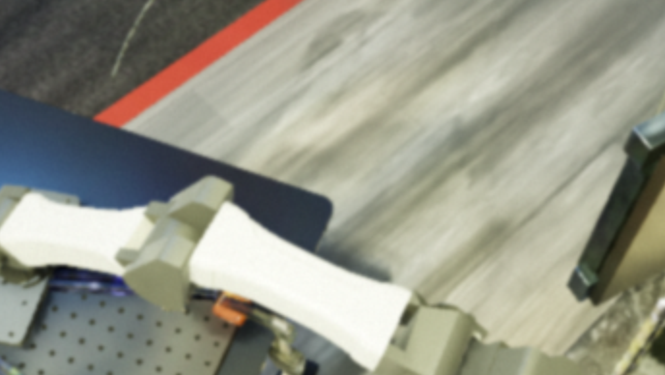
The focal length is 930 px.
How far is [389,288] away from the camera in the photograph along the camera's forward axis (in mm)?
782

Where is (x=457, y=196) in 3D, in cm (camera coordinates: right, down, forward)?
(27.9, 1.9, 205.5)

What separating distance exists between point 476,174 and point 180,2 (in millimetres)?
877

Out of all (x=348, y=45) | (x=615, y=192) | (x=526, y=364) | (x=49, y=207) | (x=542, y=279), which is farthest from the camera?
(x=348, y=45)

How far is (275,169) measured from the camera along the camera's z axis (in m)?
2.105

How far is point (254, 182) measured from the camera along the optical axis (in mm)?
1229

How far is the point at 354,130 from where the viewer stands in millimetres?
2154

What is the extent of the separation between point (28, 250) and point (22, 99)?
39.8 cm

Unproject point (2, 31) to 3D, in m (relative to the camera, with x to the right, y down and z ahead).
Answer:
(-0.804, -0.380, 2.332)

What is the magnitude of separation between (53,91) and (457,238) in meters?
1.014

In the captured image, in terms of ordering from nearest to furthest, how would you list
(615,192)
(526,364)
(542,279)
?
(526,364)
(615,192)
(542,279)

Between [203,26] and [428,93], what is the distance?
0.586 m

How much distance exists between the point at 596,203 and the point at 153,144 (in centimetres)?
113.6

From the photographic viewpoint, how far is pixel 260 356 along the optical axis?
1.104 meters

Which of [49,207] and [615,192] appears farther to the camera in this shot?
[49,207]

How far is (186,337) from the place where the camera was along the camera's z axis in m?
1.107

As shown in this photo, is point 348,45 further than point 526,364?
Yes

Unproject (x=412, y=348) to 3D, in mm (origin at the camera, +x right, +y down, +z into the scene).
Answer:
(67, 134, 763)

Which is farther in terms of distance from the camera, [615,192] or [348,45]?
[348,45]

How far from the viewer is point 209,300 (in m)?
1.130

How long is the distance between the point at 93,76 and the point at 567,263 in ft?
3.909

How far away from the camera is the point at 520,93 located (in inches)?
86.51

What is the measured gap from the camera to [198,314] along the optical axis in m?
1.121
